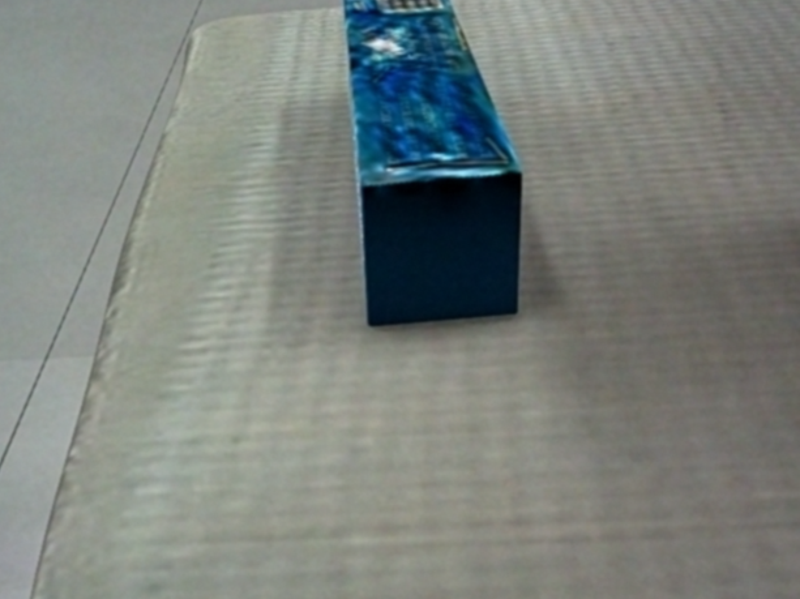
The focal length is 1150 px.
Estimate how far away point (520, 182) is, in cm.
35.3
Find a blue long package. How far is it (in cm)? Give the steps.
Position in the image: (470, 215)
Endpoints: (353, 157), (511, 145)
Size in the image = √((511 - 353)² + (157 - 145)²) = 158 px
True size ≈ 5.1 cm
Depth = focal length · true size / size in the image = 1150 · 5.1 / 158 = 37.1 cm
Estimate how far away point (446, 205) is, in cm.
35.6
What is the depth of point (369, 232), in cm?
35.9
